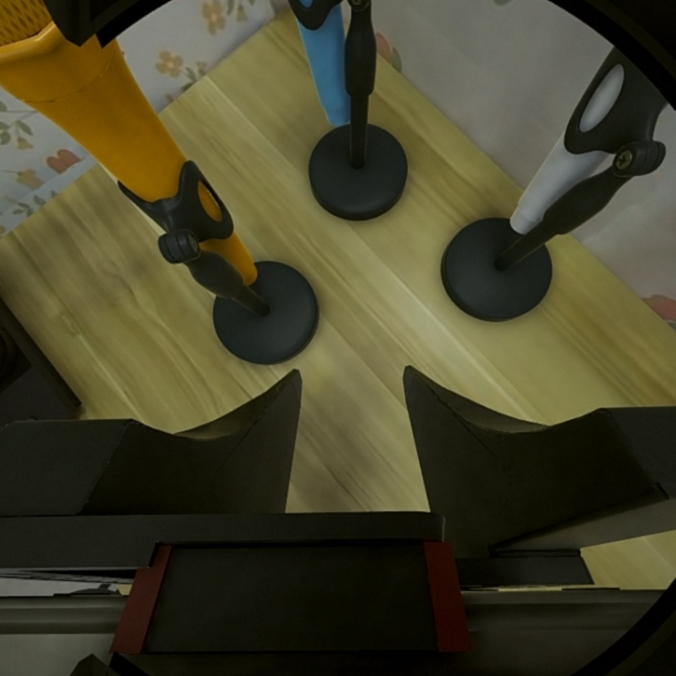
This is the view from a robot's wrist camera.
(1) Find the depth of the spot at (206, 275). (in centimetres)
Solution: 19.0 centimetres.
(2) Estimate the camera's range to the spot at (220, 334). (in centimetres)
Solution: 32.3 centimetres.
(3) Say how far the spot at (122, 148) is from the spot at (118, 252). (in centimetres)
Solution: 28.0 centimetres.
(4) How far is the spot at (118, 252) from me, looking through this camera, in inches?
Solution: 14.1 inches.
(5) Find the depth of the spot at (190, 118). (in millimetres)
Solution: 377 millimetres.
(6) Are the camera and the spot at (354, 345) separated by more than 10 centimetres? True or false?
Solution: True.
